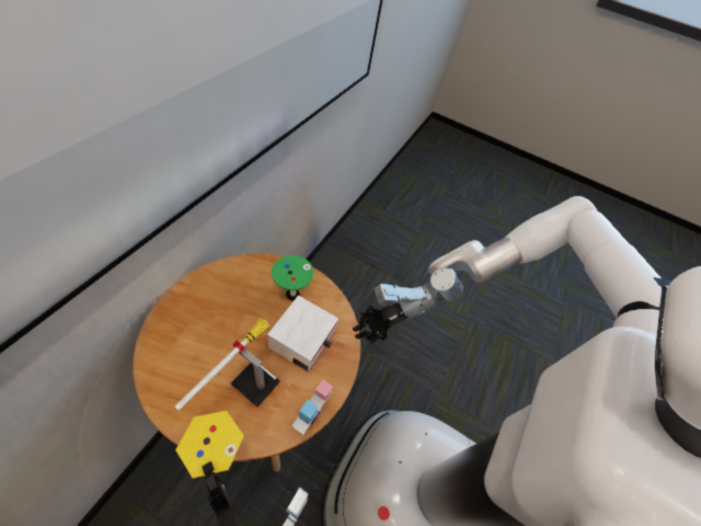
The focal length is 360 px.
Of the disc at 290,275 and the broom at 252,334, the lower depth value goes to the broom.
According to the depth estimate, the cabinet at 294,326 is 93.0 cm from the camera.
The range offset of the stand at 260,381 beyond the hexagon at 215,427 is 11.0 cm.
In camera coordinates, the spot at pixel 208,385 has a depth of 89.0 cm.
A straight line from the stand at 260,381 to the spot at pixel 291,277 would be 29.8 cm long.
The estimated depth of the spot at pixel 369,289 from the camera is 207.4 cm.
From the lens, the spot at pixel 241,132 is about 95.5 cm away.
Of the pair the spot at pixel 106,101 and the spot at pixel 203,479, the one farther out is the spot at pixel 203,479.
